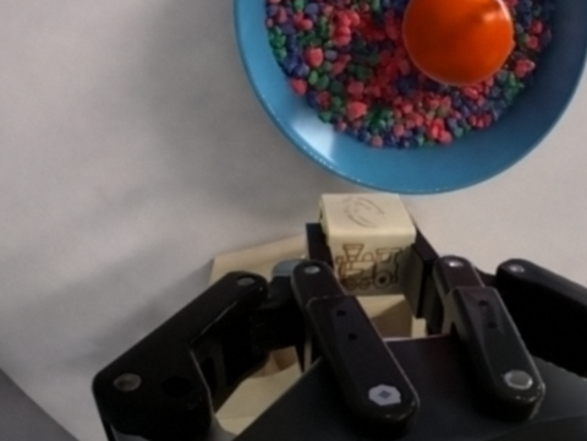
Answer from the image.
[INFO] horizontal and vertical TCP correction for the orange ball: Right 45 millimetres, up 90 millimetres
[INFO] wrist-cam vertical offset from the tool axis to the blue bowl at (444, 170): Up 16 millimetres
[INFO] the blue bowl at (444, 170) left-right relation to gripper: Right
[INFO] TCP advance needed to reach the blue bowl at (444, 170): 57 millimetres
